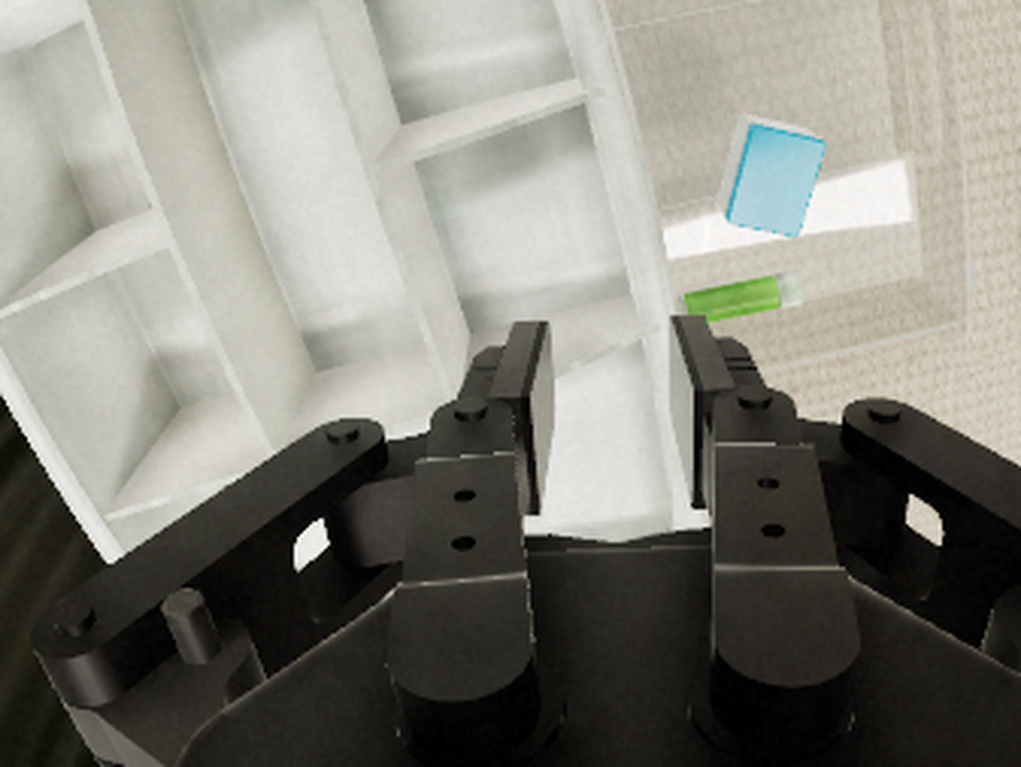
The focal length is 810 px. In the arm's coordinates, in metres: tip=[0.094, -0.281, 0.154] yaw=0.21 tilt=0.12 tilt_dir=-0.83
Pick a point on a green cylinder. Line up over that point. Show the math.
Green cylinder: pixel (719, 304)
Spot straight below the gripper: (593, 264)
Gap right in the picture ≈ 0.057 m
Gap up in the picture ≈ -0.065 m
Picture right, in the arm's axes = (cos(yaw), sin(yaw)) = (cos(0.21), sin(0.21)) = (0.978, 0.208)
Picture up, in the arm's axes = (-sin(yaw), cos(yaw)) = (-0.208, 0.978)
Move = gap right × picture right + gap up × picture up = 0.057 × (0.978, 0.208) + (-0.065) × (-0.208, 0.978) = (0.069, -0.052) m
New position = tip + move = (0.094, -0.281) + (0.069, -0.052) = (0.163, -0.333) m
Length of the move = √(0.069² + (-0.052)²) = 0.086 m
Lined up already (within 0.02 m)? 0.086 ≥ 0.02, so no
